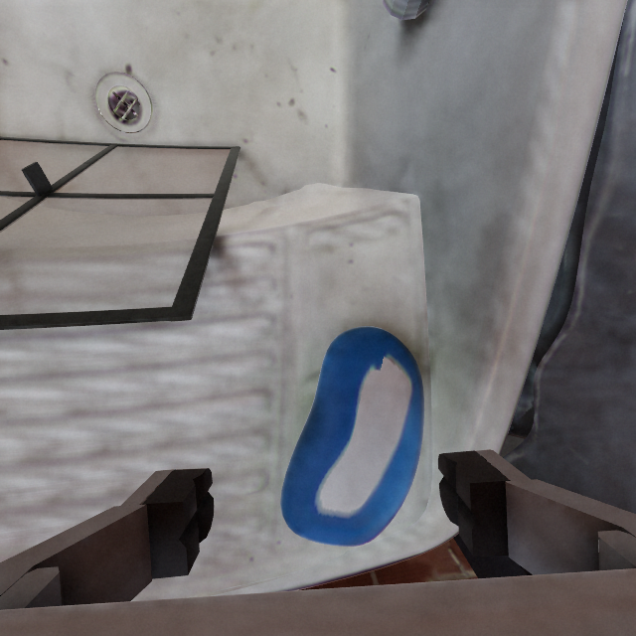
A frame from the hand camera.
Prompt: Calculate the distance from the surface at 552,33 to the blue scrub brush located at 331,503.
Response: 7.9 inches

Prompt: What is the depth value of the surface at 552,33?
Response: 3.9 inches

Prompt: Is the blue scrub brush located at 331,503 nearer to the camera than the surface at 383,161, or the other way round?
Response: the blue scrub brush located at 331,503

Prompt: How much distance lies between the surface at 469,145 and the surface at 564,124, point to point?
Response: 1.6 inches

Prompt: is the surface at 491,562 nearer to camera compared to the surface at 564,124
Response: no

